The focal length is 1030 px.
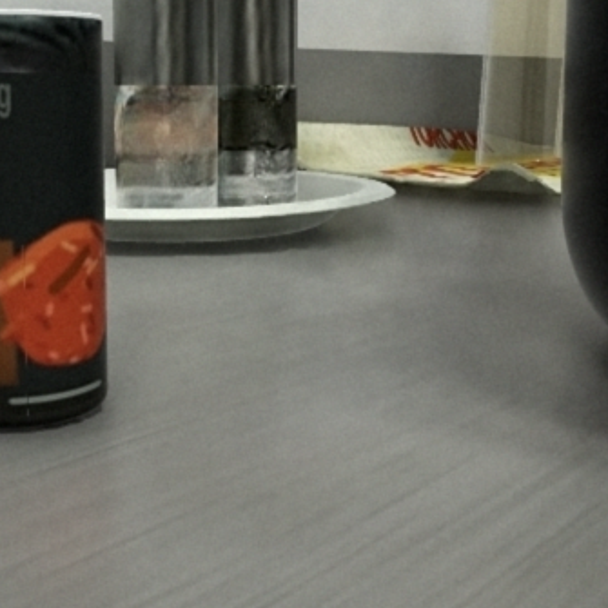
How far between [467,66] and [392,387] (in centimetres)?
77.8

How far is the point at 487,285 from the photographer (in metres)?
0.39

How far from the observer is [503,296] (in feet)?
1.23

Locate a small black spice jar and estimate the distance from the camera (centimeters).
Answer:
(39, 254), 21.9 centimeters

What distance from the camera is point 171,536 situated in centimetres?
17.9

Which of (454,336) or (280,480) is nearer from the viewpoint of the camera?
(280,480)

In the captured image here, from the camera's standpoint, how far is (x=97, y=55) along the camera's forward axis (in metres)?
0.22

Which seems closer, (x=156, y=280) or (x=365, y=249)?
(x=156, y=280)

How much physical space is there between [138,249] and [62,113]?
0.25 meters

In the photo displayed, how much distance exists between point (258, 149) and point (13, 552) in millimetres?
400

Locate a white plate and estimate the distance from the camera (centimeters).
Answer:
(200, 224), 46.5 centimeters

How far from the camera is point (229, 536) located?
179 mm

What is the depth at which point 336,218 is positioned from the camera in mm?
576

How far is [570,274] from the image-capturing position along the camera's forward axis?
416 mm

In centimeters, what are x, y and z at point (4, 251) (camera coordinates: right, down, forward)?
(-6.4, -1.1, 21.7)

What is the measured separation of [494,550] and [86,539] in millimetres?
68

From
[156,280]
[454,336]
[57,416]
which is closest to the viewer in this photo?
[57,416]

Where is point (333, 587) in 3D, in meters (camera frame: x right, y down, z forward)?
(0.004, 0.043, 0.162)

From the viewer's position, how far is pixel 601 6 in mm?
253
